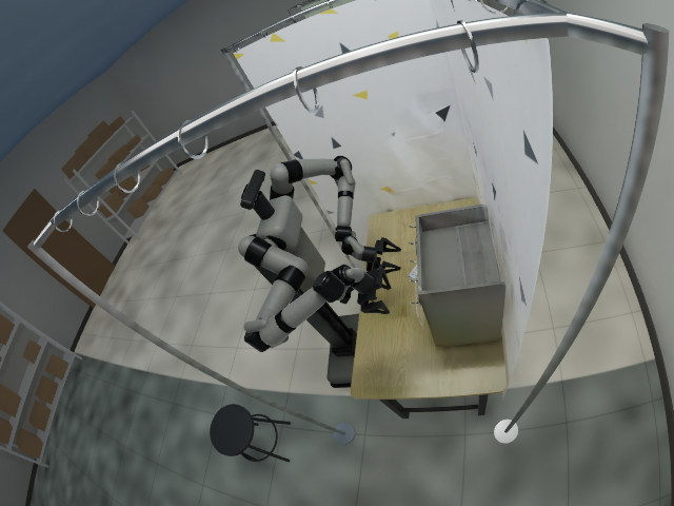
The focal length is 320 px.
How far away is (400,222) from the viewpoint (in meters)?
1.676

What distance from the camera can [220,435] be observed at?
5.109ft

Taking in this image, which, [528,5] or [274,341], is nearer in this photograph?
[528,5]

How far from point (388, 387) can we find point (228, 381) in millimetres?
601

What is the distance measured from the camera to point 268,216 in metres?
1.096

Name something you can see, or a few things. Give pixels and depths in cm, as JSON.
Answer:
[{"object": "stool", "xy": [229, 436], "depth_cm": 153.6}]

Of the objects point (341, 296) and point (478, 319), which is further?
point (478, 319)

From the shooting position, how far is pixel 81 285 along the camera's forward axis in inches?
22.67

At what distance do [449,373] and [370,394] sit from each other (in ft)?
1.041

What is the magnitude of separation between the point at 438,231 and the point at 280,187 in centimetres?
60.3

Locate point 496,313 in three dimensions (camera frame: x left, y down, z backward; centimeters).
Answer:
(-51.7, 19.6, -93.5)

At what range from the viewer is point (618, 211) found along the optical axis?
23.1 cm

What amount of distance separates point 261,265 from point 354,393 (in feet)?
2.063

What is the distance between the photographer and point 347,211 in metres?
1.233

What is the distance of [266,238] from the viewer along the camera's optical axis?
1076 millimetres

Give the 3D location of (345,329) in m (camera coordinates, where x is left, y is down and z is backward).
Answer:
(-0.053, 0.451, -1.850)

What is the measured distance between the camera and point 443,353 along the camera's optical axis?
115.2 centimetres

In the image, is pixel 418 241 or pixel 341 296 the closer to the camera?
pixel 341 296
